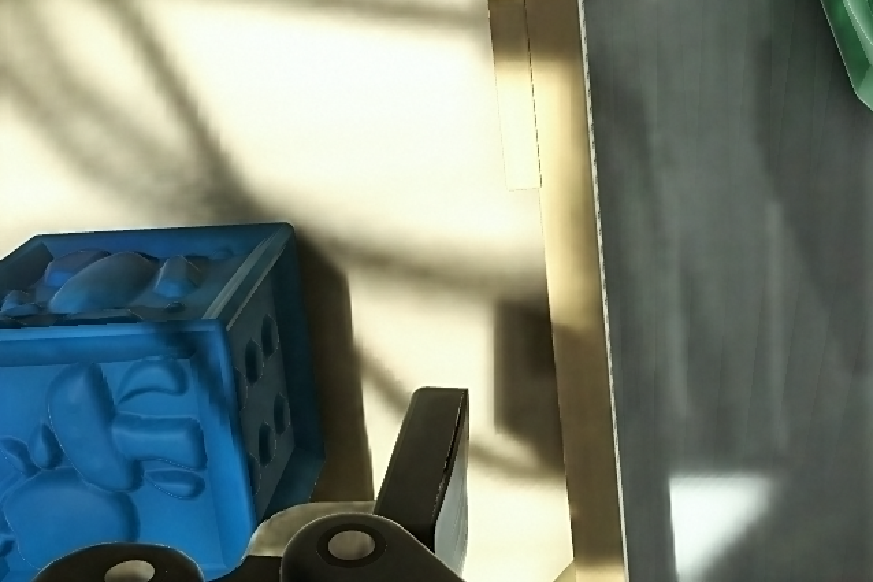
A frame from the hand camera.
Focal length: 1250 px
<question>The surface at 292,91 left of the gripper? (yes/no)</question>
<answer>yes</answer>
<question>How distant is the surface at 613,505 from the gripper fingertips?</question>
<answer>50 mm</answer>
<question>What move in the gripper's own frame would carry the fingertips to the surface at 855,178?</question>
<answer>right 25 mm, up 13 mm and forward 86 mm</answer>
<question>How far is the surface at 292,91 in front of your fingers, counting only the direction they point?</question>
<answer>80 mm</answer>
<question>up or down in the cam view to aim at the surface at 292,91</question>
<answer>up</answer>
